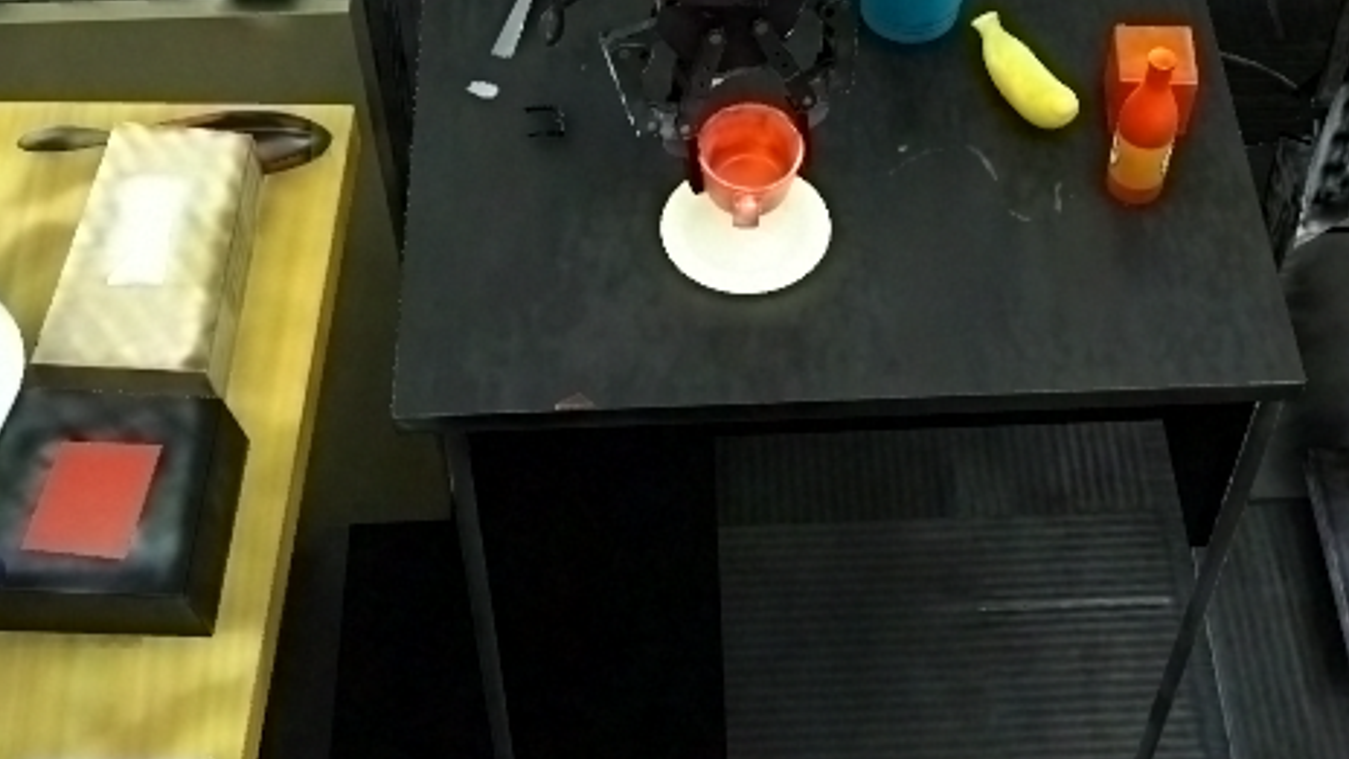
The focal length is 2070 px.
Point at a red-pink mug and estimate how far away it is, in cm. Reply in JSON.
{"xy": [742, 187], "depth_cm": 113.2}
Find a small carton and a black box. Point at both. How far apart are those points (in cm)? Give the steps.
Small carton: at (109, 306), depth ≈ 106.7 cm
Black box: at (152, 478), depth ≈ 100.1 cm
Difference in the image plane ≈ 9.1 cm
Depth difference = 106.7 − 100.1 = 6.6 cm
Total distance = √(difference in the image plane² + depth difference²) = √(9.1² + 6.6²) = 11.2 cm
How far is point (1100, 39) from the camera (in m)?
1.305
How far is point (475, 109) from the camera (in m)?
1.253
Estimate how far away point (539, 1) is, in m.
1.313
